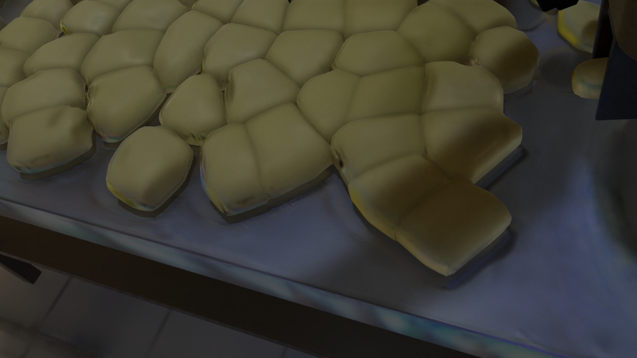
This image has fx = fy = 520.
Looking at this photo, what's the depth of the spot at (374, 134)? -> Approximately 32.2 cm.
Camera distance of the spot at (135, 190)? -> Approximately 33.7 cm.
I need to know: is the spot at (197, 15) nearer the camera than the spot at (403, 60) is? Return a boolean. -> False
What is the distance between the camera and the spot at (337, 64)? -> Approximately 37.2 cm.
